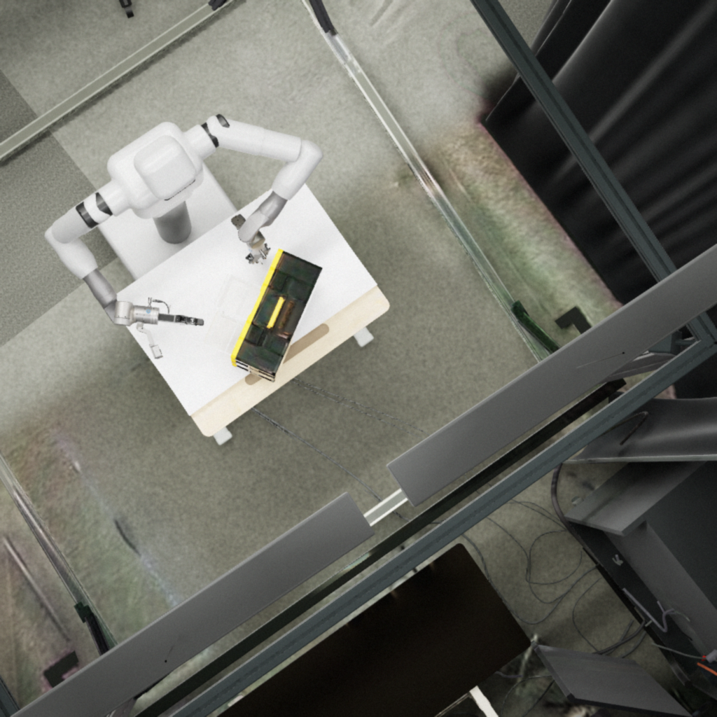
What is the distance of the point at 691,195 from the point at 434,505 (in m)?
1.329

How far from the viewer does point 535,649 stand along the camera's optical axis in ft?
17.209

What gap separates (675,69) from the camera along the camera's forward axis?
3.822 m

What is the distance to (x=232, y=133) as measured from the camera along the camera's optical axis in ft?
13.907

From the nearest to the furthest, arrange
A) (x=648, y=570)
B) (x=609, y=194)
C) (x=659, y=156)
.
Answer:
1. (x=609, y=194)
2. (x=659, y=156)
3. (x=648, y=570)

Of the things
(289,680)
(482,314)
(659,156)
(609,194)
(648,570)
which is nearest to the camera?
(609,194)

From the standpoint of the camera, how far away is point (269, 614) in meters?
5.397

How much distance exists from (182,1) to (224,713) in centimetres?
284.3

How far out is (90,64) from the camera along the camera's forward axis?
5.525 meters

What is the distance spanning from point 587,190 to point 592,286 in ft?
1.654

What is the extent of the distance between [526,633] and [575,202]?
1.728 m

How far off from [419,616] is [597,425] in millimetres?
1401

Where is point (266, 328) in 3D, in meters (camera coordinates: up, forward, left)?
(0.097, 4.417, 0.299)

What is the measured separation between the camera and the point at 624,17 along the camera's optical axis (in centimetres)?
389.4

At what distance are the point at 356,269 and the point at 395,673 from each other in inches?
55.17

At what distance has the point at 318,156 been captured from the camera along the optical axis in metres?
4.327

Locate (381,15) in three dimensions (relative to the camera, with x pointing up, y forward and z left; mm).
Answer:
(1418, 5623, -94)

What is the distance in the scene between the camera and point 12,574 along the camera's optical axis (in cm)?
534.3

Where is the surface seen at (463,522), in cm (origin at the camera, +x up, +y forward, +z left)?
(-42.3, 351.2, -27.2)

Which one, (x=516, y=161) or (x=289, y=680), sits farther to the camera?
(x=516, y=161)

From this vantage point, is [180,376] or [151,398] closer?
[180,376]

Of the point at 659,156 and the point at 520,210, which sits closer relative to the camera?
the point at 659,156

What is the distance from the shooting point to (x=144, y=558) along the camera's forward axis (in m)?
5.382
